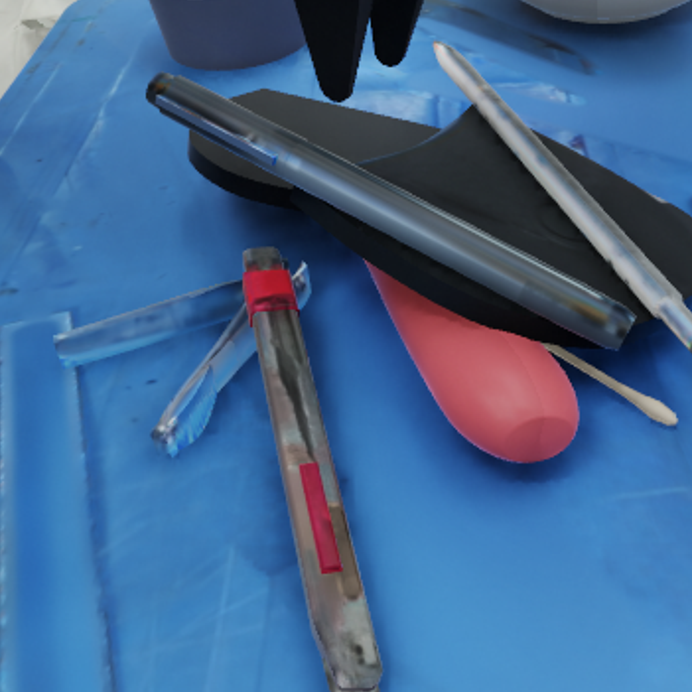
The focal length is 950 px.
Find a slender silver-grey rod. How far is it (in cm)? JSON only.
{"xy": [533, 156], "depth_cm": 27.7}
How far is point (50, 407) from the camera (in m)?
0.253
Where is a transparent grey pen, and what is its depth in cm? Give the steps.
Pixel: (560, 302)
Edge pixels: (290, 157), (626, 333)
Span in pixels = √((626 - 290)² + (333 - 157)²) = 379 px
Real span ≈ 9.0 cm
Distance = focal length × real span / span in pixels = 950 × 9.0 / 379 = 22.6 cm
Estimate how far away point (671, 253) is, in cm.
25.9
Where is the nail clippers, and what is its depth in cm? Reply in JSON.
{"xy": [227, 355], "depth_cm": 25.0}
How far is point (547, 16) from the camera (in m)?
0.436
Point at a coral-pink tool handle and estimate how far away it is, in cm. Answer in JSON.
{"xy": [493, 403], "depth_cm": 20.5}
